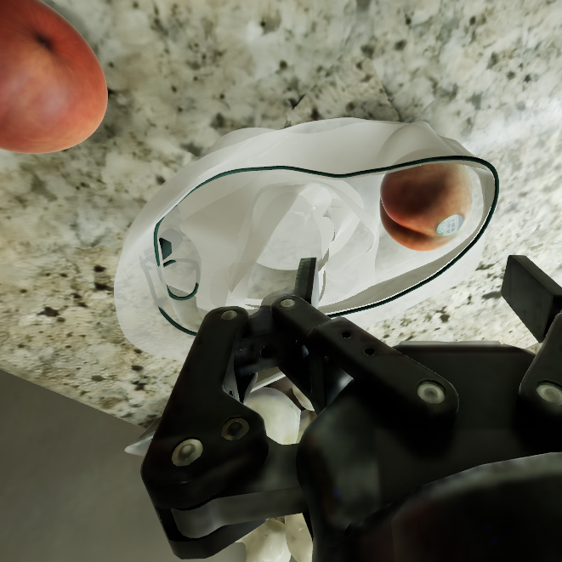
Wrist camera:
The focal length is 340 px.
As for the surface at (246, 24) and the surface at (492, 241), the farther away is the surface at (492, 241).
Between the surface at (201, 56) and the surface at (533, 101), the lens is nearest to the surface at (201, 56).
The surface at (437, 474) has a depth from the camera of six centimetres.
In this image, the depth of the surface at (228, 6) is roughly seventeen centimetres.
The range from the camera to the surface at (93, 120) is sixteen centimetres.
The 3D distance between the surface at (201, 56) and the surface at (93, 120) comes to seven centimetres.
